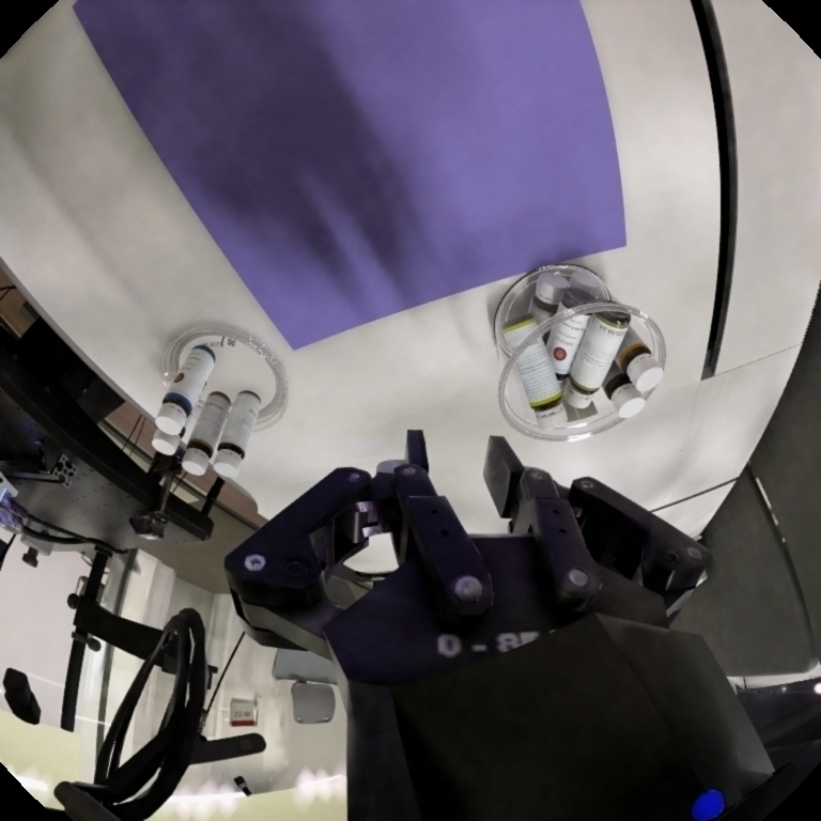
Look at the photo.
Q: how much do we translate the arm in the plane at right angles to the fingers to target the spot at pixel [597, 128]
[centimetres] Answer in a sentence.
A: The offset is 9.1 cm to the right and 17.8 cm up.
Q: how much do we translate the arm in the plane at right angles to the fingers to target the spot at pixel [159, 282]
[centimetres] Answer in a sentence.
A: The offset is 20.5 cm to the left and 9.0 cm up.
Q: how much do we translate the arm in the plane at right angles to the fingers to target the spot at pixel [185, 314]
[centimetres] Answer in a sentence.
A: The offset is 19.3 cm to the left and 6.2 cm up.
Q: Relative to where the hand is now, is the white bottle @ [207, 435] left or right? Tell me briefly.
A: From what I can see, left.
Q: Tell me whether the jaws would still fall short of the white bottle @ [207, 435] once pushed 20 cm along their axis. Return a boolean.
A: False
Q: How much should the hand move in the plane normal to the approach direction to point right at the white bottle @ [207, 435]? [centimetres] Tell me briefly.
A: Go 18.4 cm to the left and 3.9 cm down.
